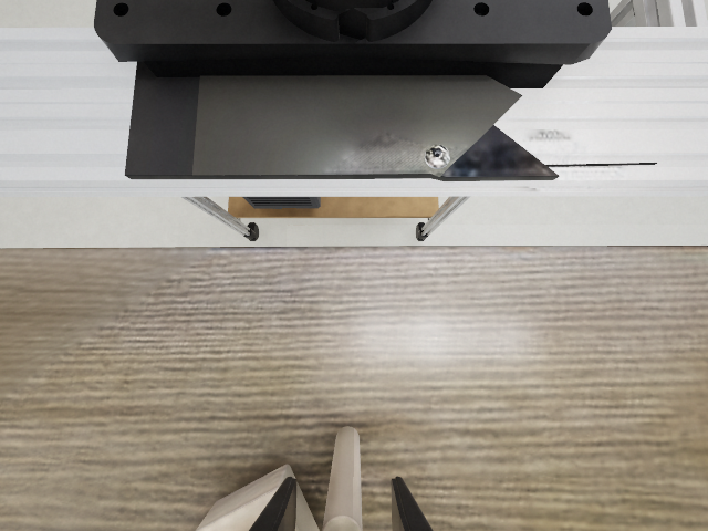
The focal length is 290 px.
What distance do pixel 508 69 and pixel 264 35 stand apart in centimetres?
10.3

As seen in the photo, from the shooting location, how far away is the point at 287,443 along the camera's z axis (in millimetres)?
110

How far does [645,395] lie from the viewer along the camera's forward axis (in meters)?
0.112

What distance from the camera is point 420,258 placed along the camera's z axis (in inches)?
4.69

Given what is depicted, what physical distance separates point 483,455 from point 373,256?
0.086m

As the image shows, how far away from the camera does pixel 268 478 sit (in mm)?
104

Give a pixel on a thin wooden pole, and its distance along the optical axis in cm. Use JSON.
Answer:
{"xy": [342, 471], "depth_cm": 8.0}

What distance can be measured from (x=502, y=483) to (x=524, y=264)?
0.272 feet

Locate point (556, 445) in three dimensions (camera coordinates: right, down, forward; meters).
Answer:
(0.076, 0.068, 0.110)

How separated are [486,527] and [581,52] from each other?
0.184m

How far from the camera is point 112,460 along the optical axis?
4.30 inches

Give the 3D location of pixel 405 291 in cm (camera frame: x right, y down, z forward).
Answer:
(2.1, 1.0, 11.7)

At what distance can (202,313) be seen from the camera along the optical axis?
0.116 metres

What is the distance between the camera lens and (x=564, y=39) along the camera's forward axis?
0.365 ft

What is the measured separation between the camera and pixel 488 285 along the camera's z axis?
0.118 m
